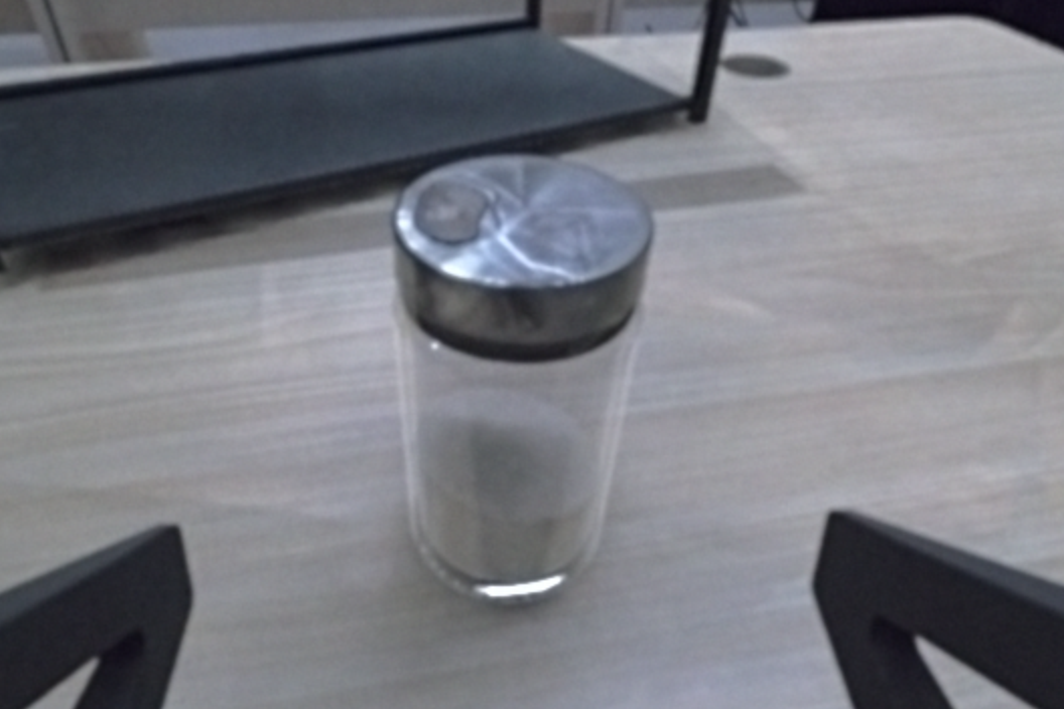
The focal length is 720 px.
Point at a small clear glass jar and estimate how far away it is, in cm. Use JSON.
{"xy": [535, 482], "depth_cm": 16.7}
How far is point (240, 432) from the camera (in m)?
0.251
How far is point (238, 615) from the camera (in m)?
0.199
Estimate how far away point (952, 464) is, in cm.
24.2
